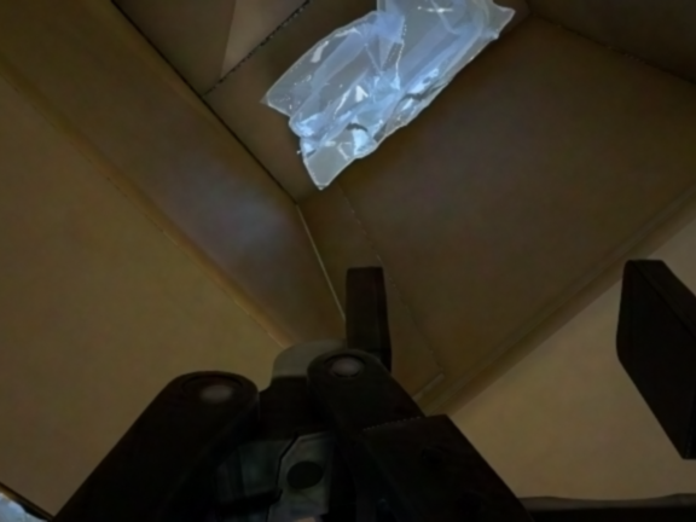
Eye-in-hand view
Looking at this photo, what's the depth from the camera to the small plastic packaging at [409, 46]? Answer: 17.8 in
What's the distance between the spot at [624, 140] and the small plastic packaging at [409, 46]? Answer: 5.0 in
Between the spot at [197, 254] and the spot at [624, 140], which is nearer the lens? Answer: the spot at [197, 254]
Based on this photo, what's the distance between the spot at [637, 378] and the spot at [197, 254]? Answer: 6.8 in
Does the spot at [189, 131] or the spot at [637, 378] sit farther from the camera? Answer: the spot at [189, 131]
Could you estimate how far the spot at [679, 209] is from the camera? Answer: 13.3 in
